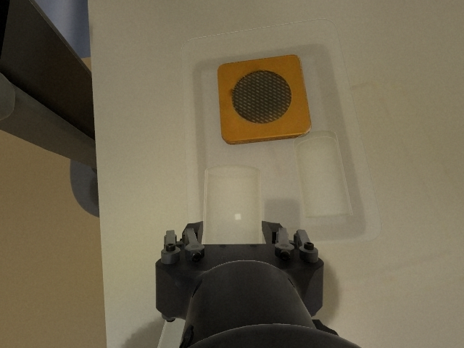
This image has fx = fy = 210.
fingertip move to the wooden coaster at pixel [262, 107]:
right 5.6 centimetres, up 16.1 centimetres, forward 12.0 centimetres
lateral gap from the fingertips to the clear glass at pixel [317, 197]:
right 11.4 centimetres
